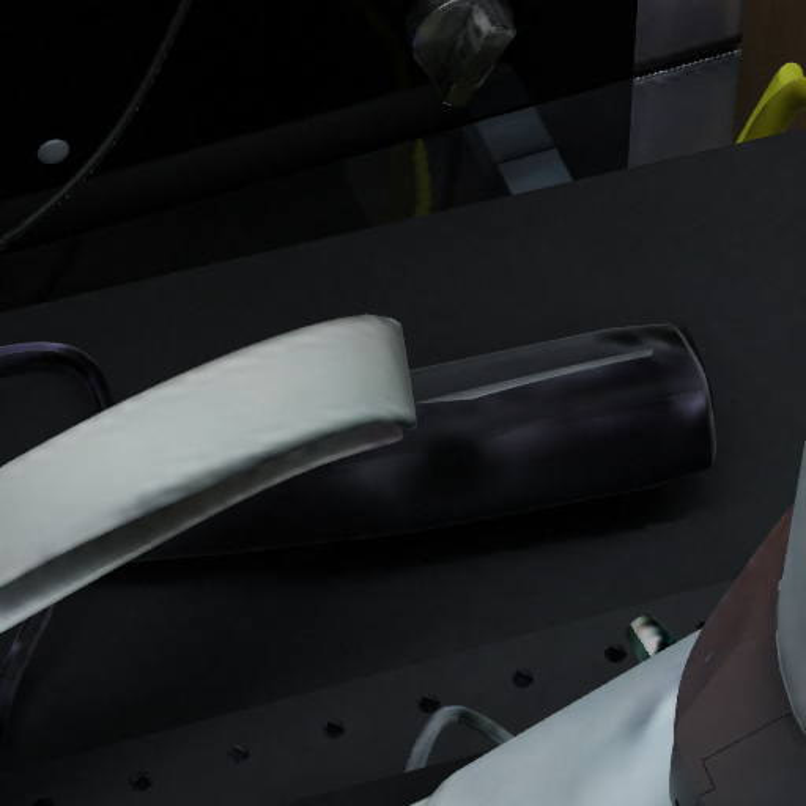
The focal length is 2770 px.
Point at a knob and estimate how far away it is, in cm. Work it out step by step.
Position in the image: (466, 55)
Edge pixels: (412, 53), (502, 53)
Apparent size = 502 - 412 = 90 px
Physical size ≈ 3.2 cm
Distance from the camera = focal length × physical size / apparent size = 2770 × 3.2 / 90 = 98.5 cm
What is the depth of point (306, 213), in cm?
102.8
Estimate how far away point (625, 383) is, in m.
0.731
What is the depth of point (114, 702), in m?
0.732
